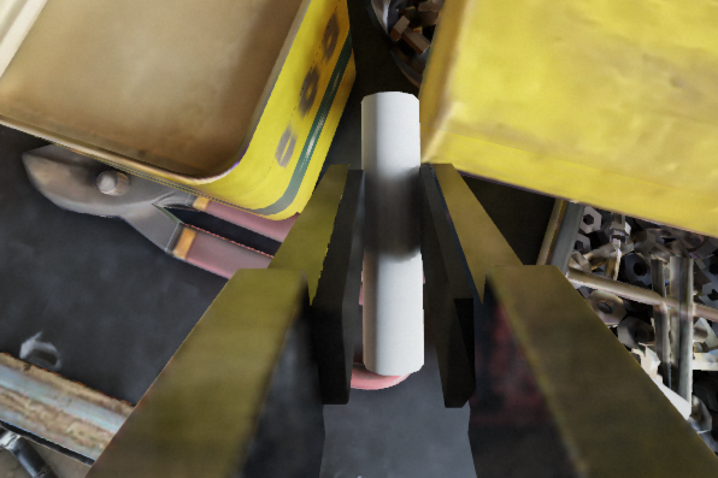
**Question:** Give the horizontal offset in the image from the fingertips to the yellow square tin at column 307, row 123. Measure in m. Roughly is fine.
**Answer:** Roughly 0.04 metres to the left for the yellow square tin at column 307, row 123.

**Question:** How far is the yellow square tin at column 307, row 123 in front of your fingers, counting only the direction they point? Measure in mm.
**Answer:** Close to 111 millimetres.

